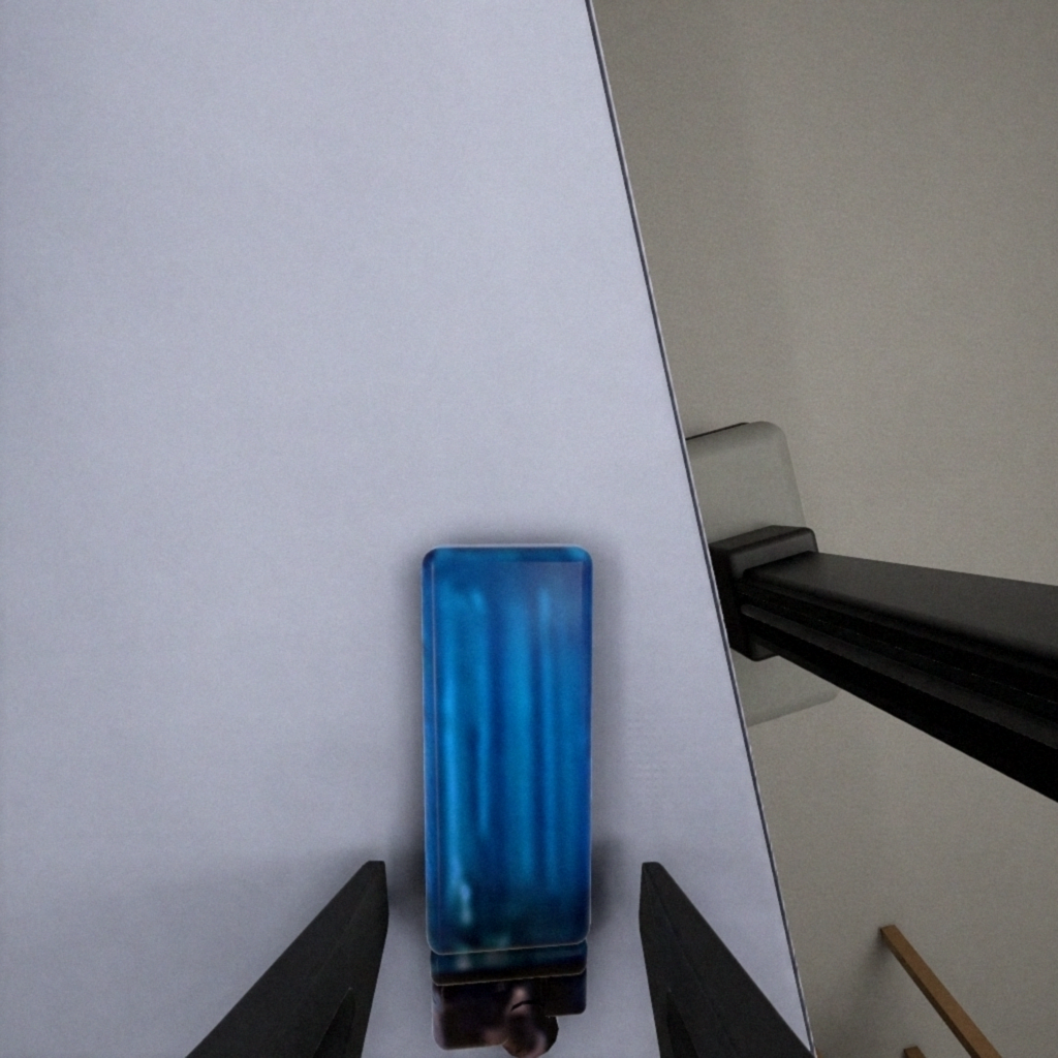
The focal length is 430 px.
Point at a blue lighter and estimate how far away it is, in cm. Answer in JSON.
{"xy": [483, 848], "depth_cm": 6.8}
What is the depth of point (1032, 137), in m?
0.857
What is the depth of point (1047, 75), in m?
0.853
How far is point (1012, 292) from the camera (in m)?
0.871
